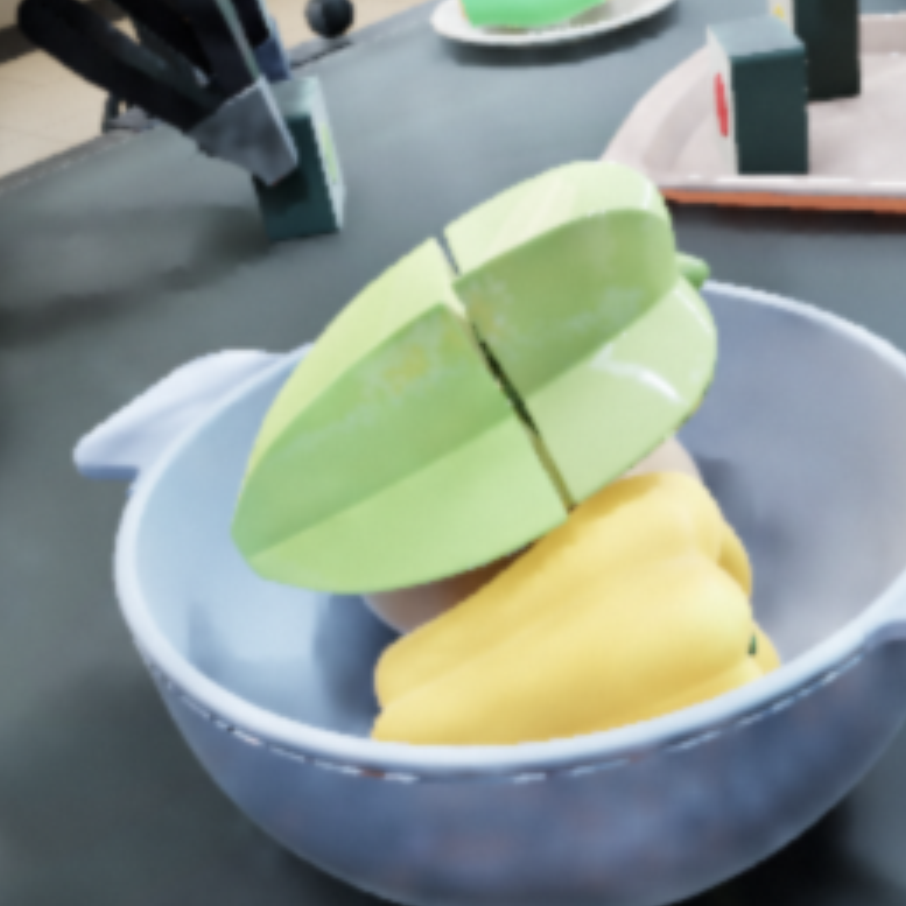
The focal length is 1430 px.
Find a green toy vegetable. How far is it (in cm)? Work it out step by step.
Pixel: (487, 358)
Endpoints: (244, 561), (677, 252)
Size in the image = sqrt((677 - 244)**2 + (561 - 252)**2) = 532 px
Actual size ~ 7.4 cm
Distance = focal length * actual size / size in the image = 1430 * 7.4 / 532 = 19.9 cm
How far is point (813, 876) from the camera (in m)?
0.206
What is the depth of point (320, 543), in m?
0.198
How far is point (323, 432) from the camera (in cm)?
19.0
